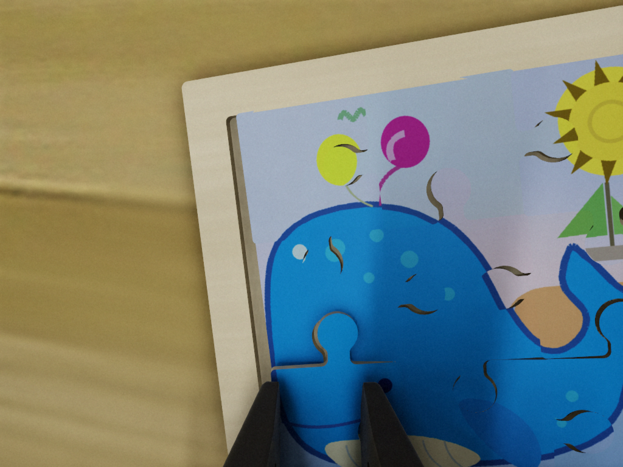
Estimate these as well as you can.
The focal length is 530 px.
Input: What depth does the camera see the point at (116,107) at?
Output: around 13.0 centimeters
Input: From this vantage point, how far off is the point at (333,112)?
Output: around 11.5 centimeters
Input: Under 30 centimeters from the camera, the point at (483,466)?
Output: yep
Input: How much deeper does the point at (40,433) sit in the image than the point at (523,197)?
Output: around 3.2 centimeters
